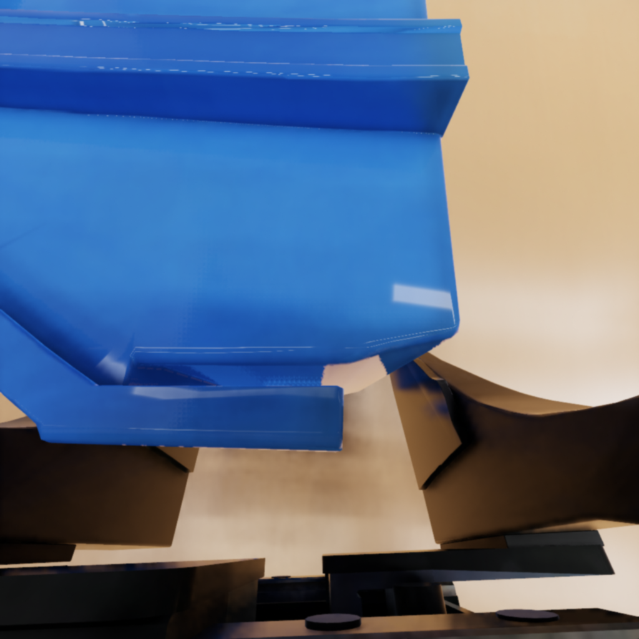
the spot at (x=591, y=90) left or right of hand: right
the spot at (x=306, y=5) separation from fingertips: 4.2 inches
approach-axis distance from the gripper tips to the spot at (x=606, y=21): 11.3 inches
remaining end effector advance to the spot at (x=591, y=90): 8.3 inches
L/R offset from the fingertips to the spot at (x=606, y=21): 10.5 inches to the right
